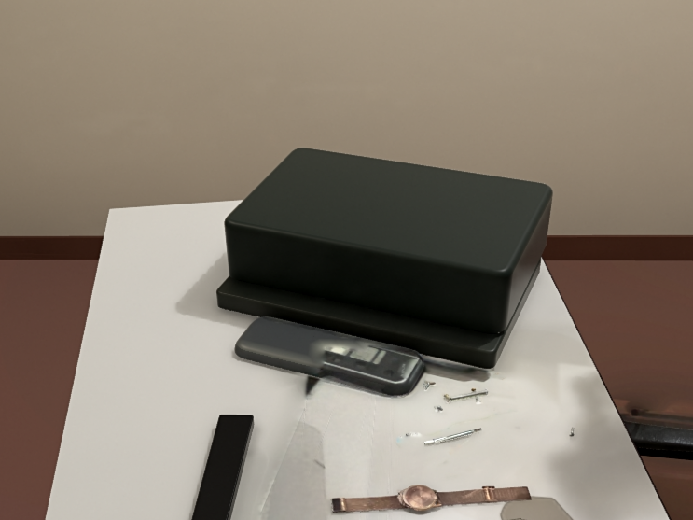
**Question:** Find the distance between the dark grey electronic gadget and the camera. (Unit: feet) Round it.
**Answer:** Roughly 4 ft.

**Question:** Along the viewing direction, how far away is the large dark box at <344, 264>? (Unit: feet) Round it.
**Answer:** Roughly 4 ft.

